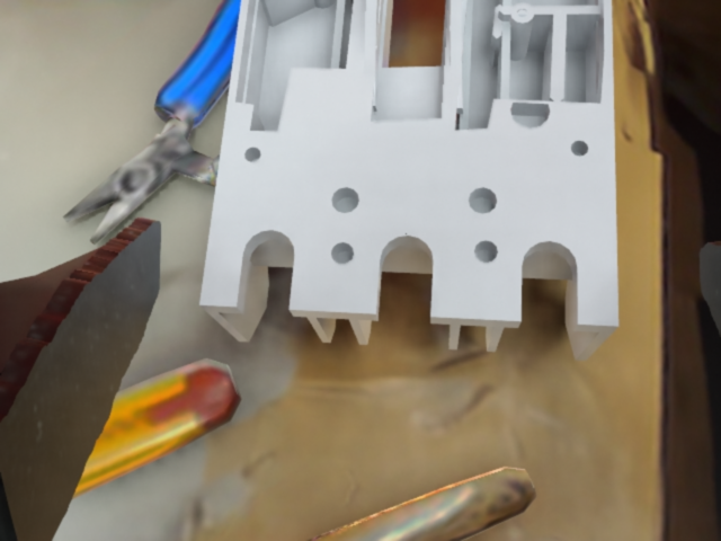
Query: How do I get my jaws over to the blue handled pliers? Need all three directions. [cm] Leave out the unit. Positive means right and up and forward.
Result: [-6.1, +0.4, +8.7]
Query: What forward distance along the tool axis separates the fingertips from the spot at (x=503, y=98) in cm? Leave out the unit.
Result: 3.2
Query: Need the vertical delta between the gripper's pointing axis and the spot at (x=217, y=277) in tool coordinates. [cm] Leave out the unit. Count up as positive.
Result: -1.1
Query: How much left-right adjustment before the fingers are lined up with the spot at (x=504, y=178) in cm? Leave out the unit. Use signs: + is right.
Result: +1.5
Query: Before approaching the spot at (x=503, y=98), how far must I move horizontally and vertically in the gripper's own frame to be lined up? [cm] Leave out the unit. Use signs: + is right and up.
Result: [+1.6, +1.5]
